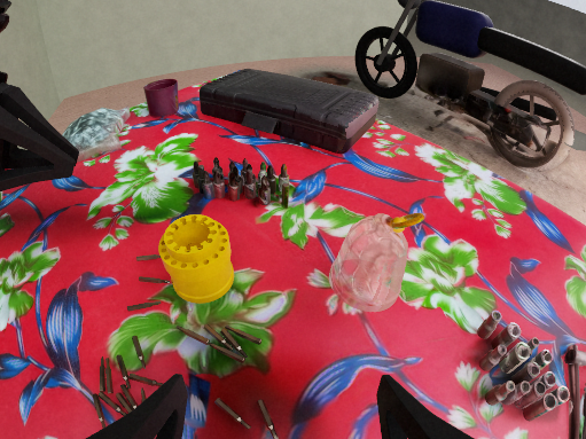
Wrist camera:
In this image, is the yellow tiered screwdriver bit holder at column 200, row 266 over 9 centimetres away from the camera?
Yes.
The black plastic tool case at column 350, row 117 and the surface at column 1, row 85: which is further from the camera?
The black plastic tool case at column 350, row 117.
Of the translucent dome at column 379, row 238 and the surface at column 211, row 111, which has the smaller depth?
The translucent dome at column 379, row 238.
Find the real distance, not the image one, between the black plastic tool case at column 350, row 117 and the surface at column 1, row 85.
Approximately 35.3 centimetres.
